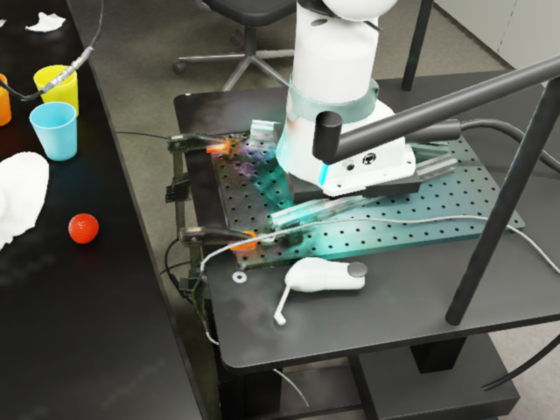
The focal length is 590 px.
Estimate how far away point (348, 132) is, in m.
0.42
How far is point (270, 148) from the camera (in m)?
1.03
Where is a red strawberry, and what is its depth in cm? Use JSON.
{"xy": [81, 222], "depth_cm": 92.2}
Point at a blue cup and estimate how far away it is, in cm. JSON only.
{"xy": [52, 116], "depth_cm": 108.9}
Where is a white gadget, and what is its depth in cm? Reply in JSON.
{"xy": [353, 273], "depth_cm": 80.9}
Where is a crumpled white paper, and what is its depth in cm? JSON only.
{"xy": [45, 24], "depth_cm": 141.5}
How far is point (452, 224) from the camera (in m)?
0.92
